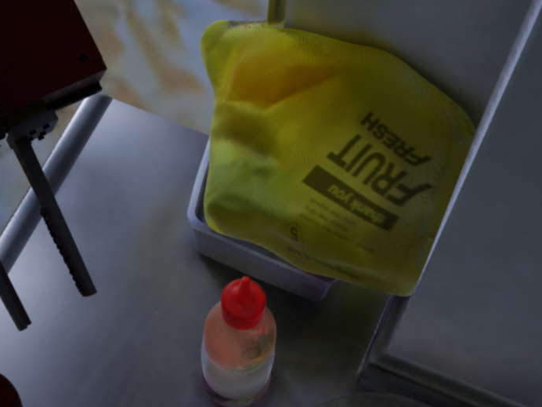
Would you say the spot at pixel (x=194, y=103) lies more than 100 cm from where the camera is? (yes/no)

Yes

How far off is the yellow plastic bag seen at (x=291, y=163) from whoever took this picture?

78.9 cm

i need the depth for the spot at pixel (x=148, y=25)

200.8 cm

